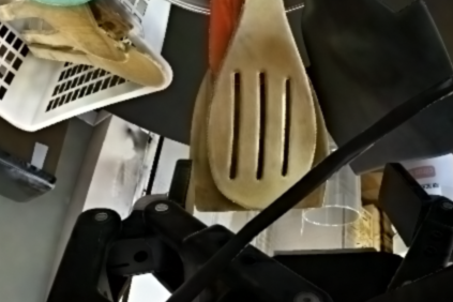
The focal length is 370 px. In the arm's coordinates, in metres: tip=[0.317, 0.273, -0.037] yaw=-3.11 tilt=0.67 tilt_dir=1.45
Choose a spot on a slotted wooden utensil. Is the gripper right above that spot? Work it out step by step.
Slotted wooden utensil: pixel (257, 23)
Going straight down, the gripper lands at: (291, 94)
Error right in the image ≈ -0.022 m
Error up in the image ≈ 0.025 m
Image right, in the arm's axes = (cos(yaw), sin(yaw)) = (cos(-3.11), sin(-3.11)) = (-1.000, -0.032)
Image up, in the arm's axes = (-sin(yaw), cos(yaw)) = (0.032, -1.000)
Move = error right * image right + error up * image up = -0.022 * (-1.000, -0.032) + 0.025 * (0.032, -1.000) = (0.023, -0.024) m
Target = tip + move = (0.317, 0.273) + (0.023, -0.024) = (0.340, 0.249) m
Length of the move = sqrt(0.023^2 + (-0.024)^2) = 0.033 m
Lined up (within 0.02 m)? 0.033 >= 0.02, so no
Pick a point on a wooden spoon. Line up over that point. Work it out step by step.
Wooden spoon: pixel (149, 69)
Going straight down, the gripper lands at: (291, 94)
Error right in the image ≈ -0.113 m
Error up in the image ≈ -0.091 m (measured parallel to the ground, though from here the point appears above the landing spot)
Image right, in the arm's axes = (cos(yaw), sin(yaw)) = (cos(-3.11), sin(-3.11)) = (-1.000, -0.032)
Image up, in the arm's axes = (-sin(yaw), cos(yaw)) = (0.032, -1.000)
Move = error right * image right + error up * image up = -0.113 * (-1.000, -0.032) + (-0.091) * (0.032, -1.000) = (0.110, 0.095) m
Target = tip + move = (0.317, 0.273) + (0.110, 0.095) = (0.427, 0.368) m
Length of the move = sqrt(0.110^2 + 0.095^2) = 0.145 m
Lined up to begin with (within 0.02 m)? 0.145 >= 0.02, so no
